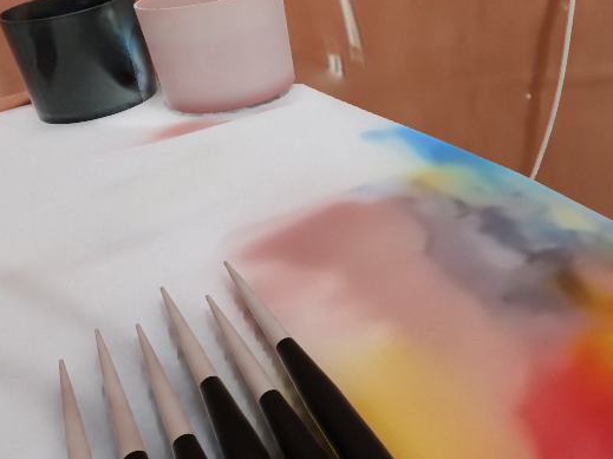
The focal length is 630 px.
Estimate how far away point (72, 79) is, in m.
0.30
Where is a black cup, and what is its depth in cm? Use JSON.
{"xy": [66, 39], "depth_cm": 29.4}
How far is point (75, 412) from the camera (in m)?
0.13
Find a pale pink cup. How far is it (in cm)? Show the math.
Position in the image: (232, 33)
Endpoints: (151, 58), (287, 31)
Size in pixels = √((287 − 151)² + (58 − 31)²) = 139 px
Physical size ≈ 6.6 cm
Depth = focal length × physical size ÷ size in pixels = 630 × 6.6 ÷ 139 = 29.9 cm
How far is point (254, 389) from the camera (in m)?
0.13
